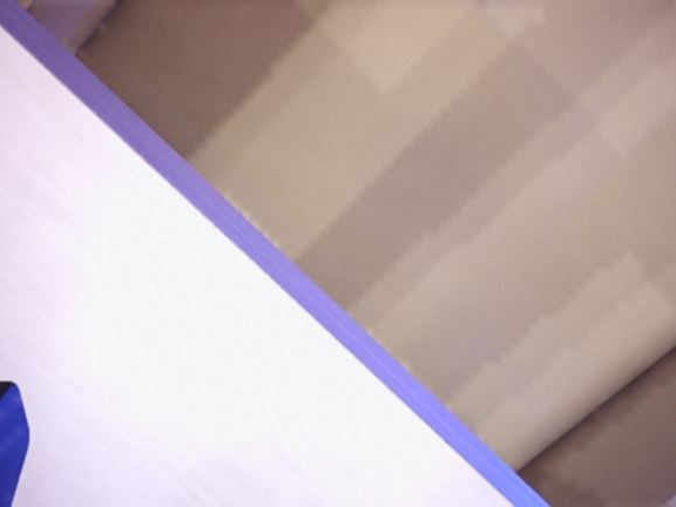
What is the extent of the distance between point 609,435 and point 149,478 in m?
0.268

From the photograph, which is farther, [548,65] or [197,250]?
[548,65]

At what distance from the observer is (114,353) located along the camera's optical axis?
0.223 meters

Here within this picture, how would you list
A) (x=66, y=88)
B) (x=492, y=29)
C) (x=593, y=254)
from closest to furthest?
(x=66, y=88)
(x=492, y=29)
(x=593, y=254)

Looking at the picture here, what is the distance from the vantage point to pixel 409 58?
15.21 inches

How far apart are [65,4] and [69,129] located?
0.147 meters

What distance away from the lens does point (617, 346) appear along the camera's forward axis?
1.395 feet

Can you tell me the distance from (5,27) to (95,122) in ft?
0.107

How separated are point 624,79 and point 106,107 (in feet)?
0.893

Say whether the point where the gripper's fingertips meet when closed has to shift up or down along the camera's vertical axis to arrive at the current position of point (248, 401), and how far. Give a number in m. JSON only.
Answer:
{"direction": "down", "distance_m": 0.022}

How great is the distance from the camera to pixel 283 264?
230mm

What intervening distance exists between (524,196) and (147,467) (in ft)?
0.816

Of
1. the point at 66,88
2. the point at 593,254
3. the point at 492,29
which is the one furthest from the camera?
the point at 593,254

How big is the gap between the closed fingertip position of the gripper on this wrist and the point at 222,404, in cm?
13.0

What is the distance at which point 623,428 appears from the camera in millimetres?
404

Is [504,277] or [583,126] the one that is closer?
[583,126]

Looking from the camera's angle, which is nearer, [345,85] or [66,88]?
[66,88]

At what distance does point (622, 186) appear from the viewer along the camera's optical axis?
1.309 feet

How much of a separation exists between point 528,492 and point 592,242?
7.59 inches

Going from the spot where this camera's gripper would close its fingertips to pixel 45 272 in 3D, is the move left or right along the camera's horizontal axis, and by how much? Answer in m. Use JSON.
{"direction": "left", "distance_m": 0.085}

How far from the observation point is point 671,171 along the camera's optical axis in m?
0.396

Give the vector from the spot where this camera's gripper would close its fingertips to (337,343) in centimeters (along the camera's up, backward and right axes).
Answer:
(-0.4, -11.5, -0.2)

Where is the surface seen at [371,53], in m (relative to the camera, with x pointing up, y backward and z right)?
(0.100, -0.387, 0.017)

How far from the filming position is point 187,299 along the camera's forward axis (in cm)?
21.7

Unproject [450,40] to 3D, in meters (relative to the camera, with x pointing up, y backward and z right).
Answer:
(0.106, -0.383, 0.056)

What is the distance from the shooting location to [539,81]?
15.20 inches

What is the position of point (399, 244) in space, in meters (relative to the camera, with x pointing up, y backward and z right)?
(0.005, -0.415, 0.033)
